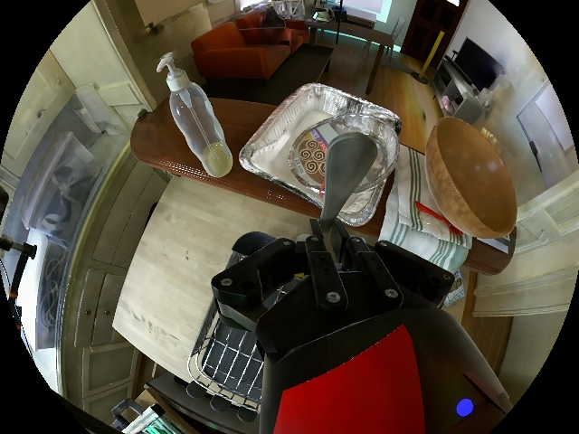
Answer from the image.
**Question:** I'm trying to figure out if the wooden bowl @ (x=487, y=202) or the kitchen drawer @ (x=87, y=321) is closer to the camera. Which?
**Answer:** wooden bowl

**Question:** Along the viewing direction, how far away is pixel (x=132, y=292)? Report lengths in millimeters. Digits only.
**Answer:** 461

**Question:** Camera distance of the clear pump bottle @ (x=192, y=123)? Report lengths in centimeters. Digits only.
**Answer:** 25.3

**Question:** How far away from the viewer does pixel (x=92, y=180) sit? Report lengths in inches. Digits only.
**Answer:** 23.6

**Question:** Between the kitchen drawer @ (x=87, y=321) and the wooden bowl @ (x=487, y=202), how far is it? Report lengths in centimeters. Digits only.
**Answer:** 160.1

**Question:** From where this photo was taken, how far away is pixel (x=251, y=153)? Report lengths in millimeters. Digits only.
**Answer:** 361

